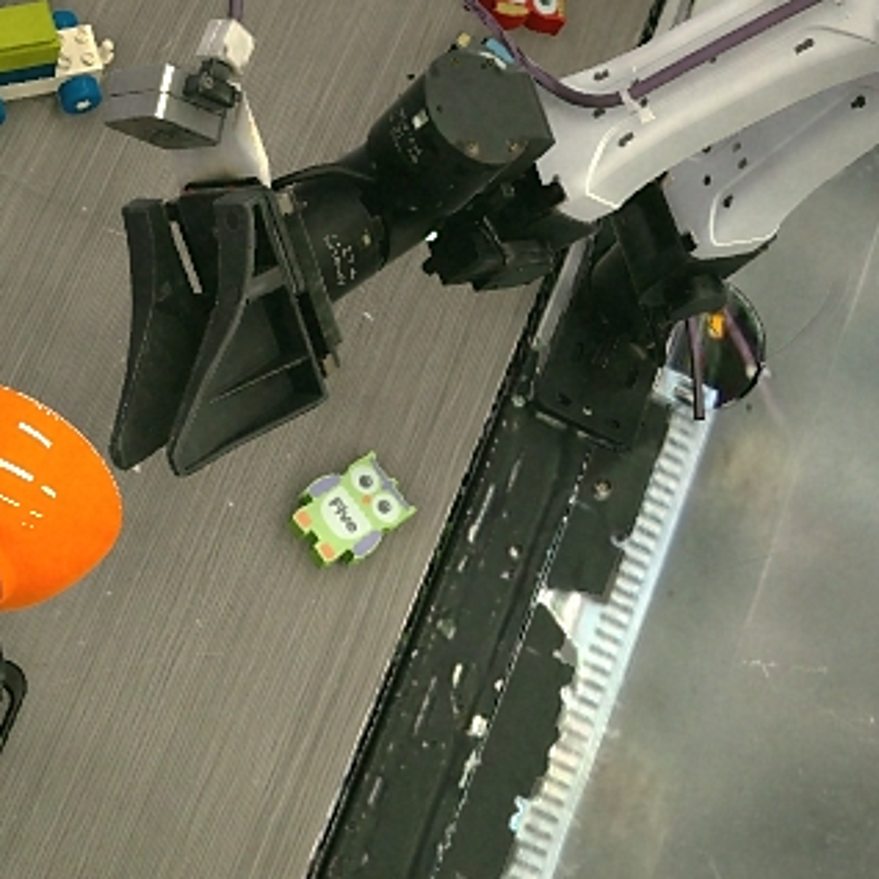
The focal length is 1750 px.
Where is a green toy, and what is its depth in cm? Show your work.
Position in the image: (346, 512)
Edge pixels: (309, 543), (390, 478)
Size in the image = sqrt((390 - 309)^2 + (543 - 478)^2) = 104 px
Physical size ≈ 6.5 cm
Depth = focal length * physical size / size in the image = 1750 * 6.5 / 104 = 109.4 cm
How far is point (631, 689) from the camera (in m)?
1.085
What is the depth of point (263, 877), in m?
1.012
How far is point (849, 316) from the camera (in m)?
1.192
